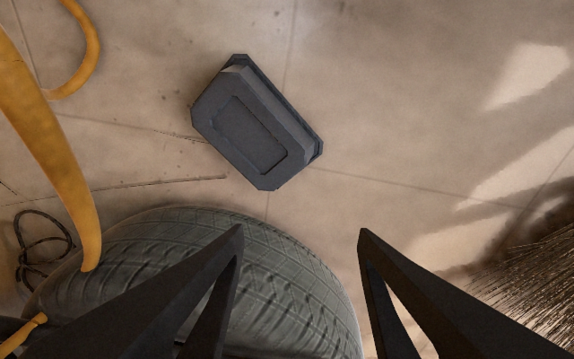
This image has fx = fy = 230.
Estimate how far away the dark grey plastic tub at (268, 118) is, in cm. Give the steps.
Actual span ~ 15.9 cm
Opposite edges: (211, 80), (294, 175)
Apparent span = sqrt((294 - 211)**2 + (175 - 80)**2) = 126 px
Distance from the camera = focal length * actual span / apparent span = 230 * 15.9 / 126 = 29.0 cm
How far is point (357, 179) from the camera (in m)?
0.366
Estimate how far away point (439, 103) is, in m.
0.303
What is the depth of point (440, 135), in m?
0.321
